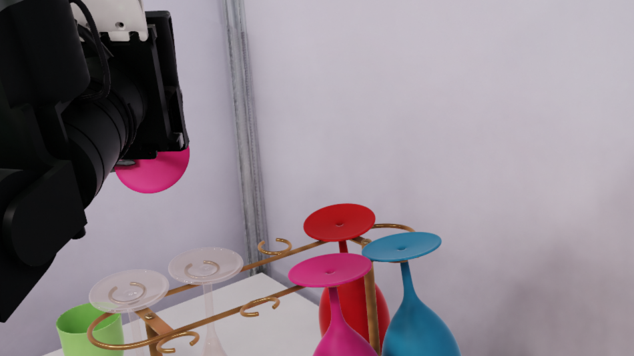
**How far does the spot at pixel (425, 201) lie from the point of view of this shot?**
44.2 in.

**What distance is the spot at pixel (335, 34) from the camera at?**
46.9 in.

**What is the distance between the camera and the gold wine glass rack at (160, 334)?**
25.0 in.

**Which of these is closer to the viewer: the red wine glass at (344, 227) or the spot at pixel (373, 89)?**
The red wine glass at (344, 227).

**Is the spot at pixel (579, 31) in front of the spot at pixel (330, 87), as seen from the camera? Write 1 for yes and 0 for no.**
1

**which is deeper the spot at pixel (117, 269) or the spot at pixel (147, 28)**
The spot at pixel (117, 269).

